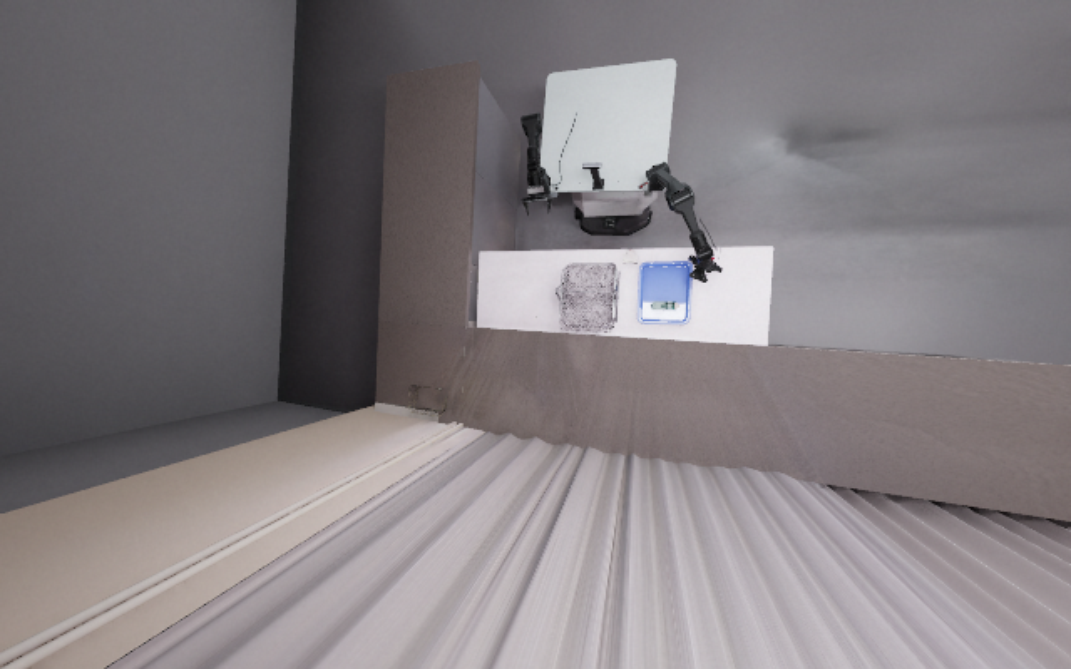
Question: Before the grasp: does the grey mesh rack fit within a 0.2 m grip aperture? Reply YES or NO.
Answer: NO.

Question: Estimate how far from the lens the grey mesh rack is.
Answer: 1.81 m.

Question: Tell me how far into the scene the blue tray sits, measured from the camera.
Answer: 1.81 m.

